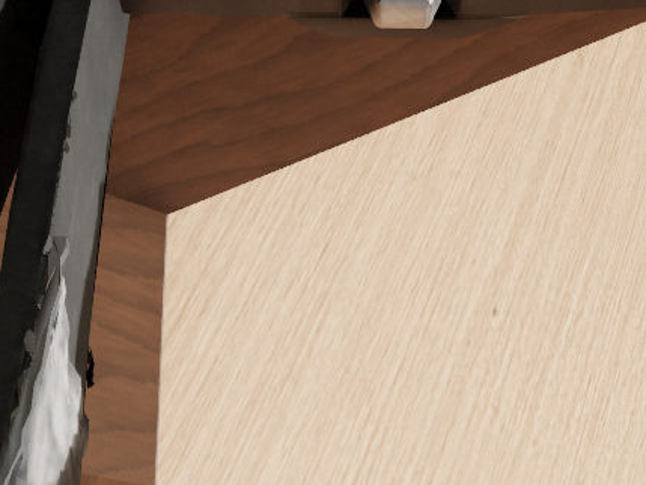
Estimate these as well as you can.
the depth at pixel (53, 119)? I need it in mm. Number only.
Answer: 96
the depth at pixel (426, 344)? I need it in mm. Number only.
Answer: 305
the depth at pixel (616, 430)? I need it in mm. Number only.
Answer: 344
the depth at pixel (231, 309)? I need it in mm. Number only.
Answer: 270
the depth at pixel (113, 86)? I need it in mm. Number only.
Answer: 117
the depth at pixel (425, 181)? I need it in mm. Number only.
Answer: 318
